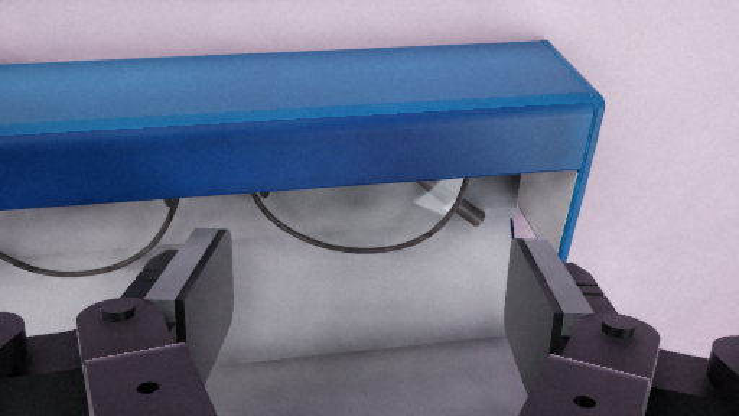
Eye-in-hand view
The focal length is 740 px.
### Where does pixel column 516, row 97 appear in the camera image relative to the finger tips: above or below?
above

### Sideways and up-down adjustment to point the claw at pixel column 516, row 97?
0.030 m right and 0.037 m up

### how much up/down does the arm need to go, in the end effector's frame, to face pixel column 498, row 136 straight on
0.030 m up

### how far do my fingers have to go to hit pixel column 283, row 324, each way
0.023 m left, 0.026 m down and 0.030 m forward

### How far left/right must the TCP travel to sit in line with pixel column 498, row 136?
0.026 m right

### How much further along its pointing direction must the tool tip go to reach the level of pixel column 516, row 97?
0.007 m

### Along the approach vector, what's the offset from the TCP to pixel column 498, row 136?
0.005 m

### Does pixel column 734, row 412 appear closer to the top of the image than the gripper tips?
no

